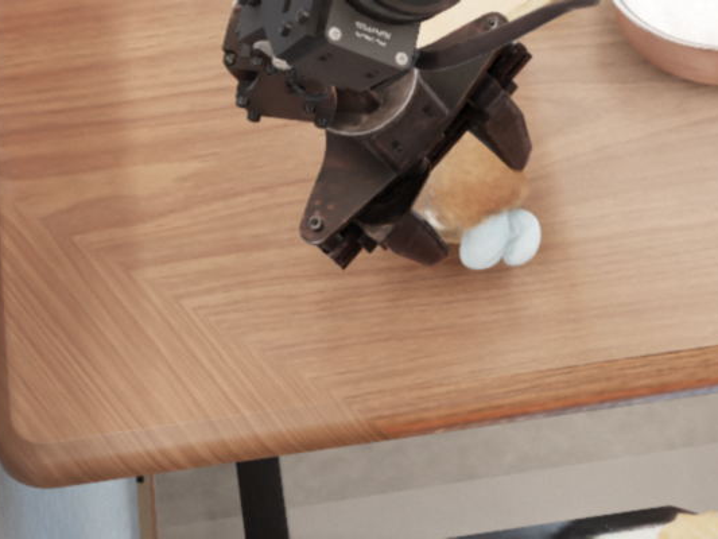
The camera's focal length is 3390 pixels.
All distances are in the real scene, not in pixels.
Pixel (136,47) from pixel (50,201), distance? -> 0.08 metres or so.
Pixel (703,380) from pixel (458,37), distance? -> 0.16 metres or so.
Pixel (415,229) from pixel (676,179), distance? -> 0.13 metres or so.
